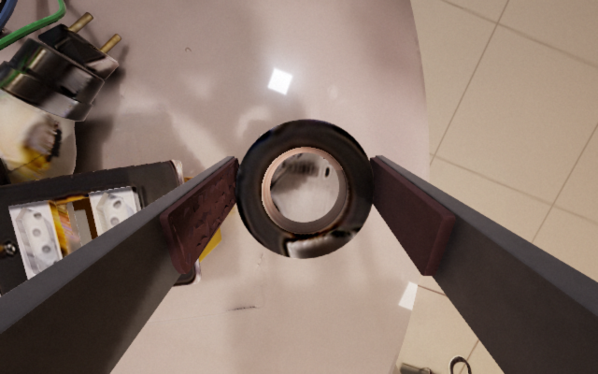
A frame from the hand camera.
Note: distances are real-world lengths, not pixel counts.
Question: What's the as-the-crow-flies distance from the spot at (453, 150) to the spot at (249, 365)? Reply in plain English.
Answer: 111.3 centimeters or so.

Question: distance from camera to the black tape roll at (292, 137)? Reply in plain English.
Answer: 8.6 centimeters or so.

Question: Give the depth of the green wire at (33, 27) relative to the camera. Reply in plain English.
Answer: That's 11.3 centimeters.

Question: what depth is the spot at (249, 365) at
Reply in plain English.
Answer: 17.3 centimeters.

Question: I need to know: is the spot at (545, 172) nearer the camera than the spot at (119, 115) is? Answer yes or no.
Answer: No.

Question: I'd like the distance from the camera to the spot at (41, 212). Reply in plain English.
Answer: About 10.2 centimeters from the camera.

Question: What's the range from the camera to the spot at (106, 156)? Reply in plain English.
Answer: Estimated at 15.7 centimeters.

Question: What's the distance to the spot at (163, 362) from the camera position? Reply in plain English.
Answer: The spot at (163, 362) sits about 17.4 centimeters away.

